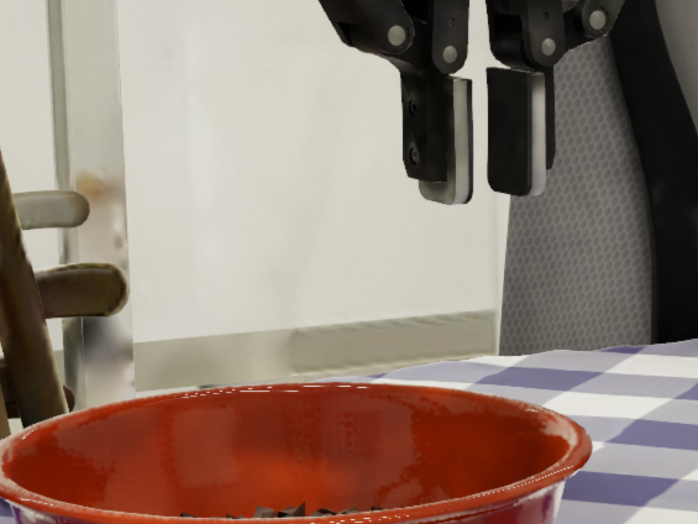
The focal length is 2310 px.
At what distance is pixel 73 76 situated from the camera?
259.3 cm

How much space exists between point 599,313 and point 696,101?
0.355 ft

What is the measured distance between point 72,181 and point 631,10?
1.64 m

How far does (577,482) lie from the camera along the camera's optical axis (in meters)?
0.80

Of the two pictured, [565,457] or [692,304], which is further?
[692,304]

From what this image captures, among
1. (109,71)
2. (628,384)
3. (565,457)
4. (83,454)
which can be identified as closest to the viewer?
(565,457)

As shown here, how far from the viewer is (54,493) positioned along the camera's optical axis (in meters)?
0.65

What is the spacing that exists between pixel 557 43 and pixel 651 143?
0.38 m

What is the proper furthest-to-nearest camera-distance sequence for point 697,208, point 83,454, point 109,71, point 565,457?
point 109,71 → point 697,208 → point 83,454 → point 565,457

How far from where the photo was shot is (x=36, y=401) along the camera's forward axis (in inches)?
79.64

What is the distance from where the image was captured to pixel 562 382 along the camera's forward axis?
965 mm

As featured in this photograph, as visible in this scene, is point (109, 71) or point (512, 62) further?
point (109, 71)

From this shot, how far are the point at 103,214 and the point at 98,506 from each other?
1.97m

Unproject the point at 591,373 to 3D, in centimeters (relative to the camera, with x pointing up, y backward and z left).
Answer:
(-4.7, -98.0, -10.3)

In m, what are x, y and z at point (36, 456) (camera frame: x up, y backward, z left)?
(-0.054, -0.644, 0.087)

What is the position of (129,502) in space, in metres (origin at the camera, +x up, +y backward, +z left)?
(-0.070, -0.674, 0.064)

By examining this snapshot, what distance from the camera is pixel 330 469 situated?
0.69 metres

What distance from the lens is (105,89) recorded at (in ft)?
8.55

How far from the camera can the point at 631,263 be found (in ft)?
3.53

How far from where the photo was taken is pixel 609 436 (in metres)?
0.86

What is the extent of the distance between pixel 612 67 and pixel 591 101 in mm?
19

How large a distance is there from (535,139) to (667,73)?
380mm

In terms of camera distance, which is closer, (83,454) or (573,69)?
(83,454)
